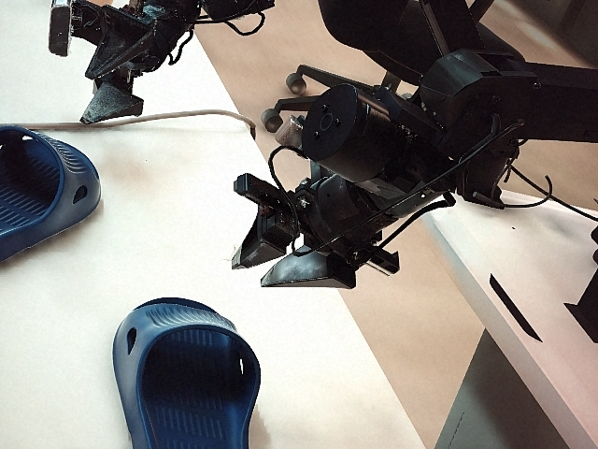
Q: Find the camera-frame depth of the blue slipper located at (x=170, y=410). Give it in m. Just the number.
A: 1.12
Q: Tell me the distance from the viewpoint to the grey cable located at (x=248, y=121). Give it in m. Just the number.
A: 1.78
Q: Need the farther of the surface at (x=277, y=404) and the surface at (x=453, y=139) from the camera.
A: surface at (x=277, y=404)
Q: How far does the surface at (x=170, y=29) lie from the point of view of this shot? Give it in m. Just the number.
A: 1.51
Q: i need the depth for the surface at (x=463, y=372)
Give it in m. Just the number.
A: 3.08
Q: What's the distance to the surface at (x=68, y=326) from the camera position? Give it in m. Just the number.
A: 1.21
